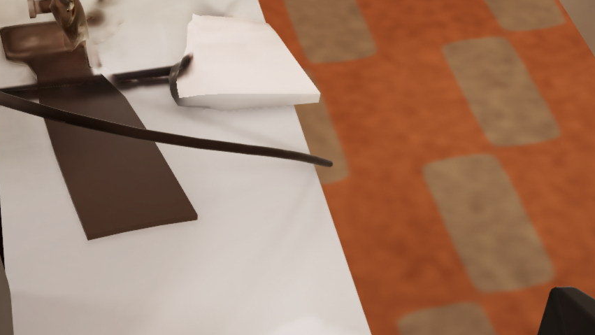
Query: Looking at this photo, what's the depth of the folded white paper at <263, 71>, in centimetres? Roughly is fine.
Result: 49 centimetres
Query: Estimate how far the folded white paper at <263, 71> lies from the spot at <221, 146> in the physical scene. Measure in centimetres. Roughly is fine.
Result: 12 centimetres
Query: Find the depth of the spot at <256, 35>. Measure in centimetres. Roughly is fine.
Result: 50 centimetres
Query: I'm wondering how far the spot at <224, 85> is from the spot at <256, 35>. Measure in centimetres. Roughly is fine.
Result: 4 centimetres
Query: Taking depth into account, what's the distance between the spot at <210, 83> and the spot at <255, 50>, in centimetres? Roughly is fine.
Result: 3 centimetres
